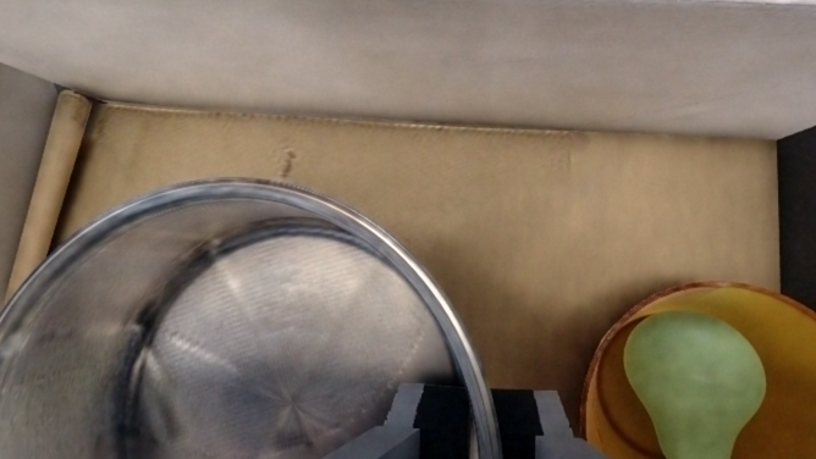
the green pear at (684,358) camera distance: 0.123 m
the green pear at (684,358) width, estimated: 0.038 m
